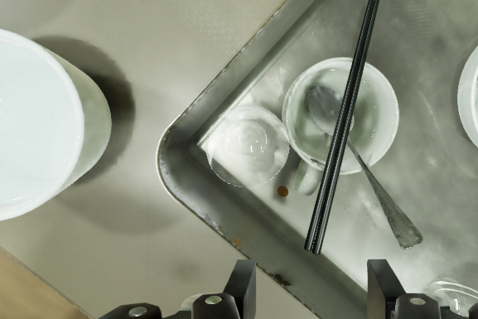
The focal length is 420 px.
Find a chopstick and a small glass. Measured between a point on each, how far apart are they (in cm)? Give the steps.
Chopstick: pixel (316, 250), depth ≈ 39.5 cm
Small glass: pixel (242, 157), depth ≈ 44.6 cm
Gap across the image ≈ 11.3 cm
Depth gap = 44.6 − 39.5 = 5.1 cm
Distance = √(gap across the image² + depth gap²) = √(11.3² + 5.1²) = 12.4 cm
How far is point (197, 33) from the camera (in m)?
0.273
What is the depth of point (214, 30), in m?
0.274
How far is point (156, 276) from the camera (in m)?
0.278
